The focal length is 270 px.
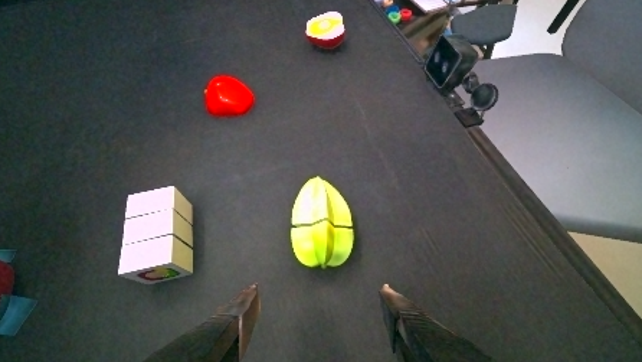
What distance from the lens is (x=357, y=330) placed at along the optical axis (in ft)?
0.657

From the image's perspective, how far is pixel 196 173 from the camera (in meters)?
0.279

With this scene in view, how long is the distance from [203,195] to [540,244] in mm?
308

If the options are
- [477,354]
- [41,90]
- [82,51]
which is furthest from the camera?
[82,51]

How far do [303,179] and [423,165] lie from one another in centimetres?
12.5

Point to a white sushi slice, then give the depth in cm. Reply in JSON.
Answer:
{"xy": [174, 222], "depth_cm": 21.3}

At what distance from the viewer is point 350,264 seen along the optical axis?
0.227 meters

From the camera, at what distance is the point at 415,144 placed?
292 millimetres

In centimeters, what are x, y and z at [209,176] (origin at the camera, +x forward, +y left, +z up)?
(27.7, 11.3, 0.4)

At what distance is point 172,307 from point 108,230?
10.2 centimetres

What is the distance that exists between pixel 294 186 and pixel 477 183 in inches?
7.05

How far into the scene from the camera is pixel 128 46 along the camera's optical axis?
399mm

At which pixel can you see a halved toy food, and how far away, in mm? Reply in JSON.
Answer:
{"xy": [318, 26], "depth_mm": 368}

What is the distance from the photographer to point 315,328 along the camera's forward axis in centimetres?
20.2

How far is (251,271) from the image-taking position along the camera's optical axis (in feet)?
0.739

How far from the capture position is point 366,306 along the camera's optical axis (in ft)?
0.686

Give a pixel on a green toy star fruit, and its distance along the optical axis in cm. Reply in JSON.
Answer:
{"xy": [317, 245], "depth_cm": 20.2}

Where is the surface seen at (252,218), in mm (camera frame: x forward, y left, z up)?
(251, 63, -35)

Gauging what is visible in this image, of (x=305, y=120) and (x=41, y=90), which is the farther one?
(x=41, y=90)

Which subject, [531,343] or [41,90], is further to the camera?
[41,90]
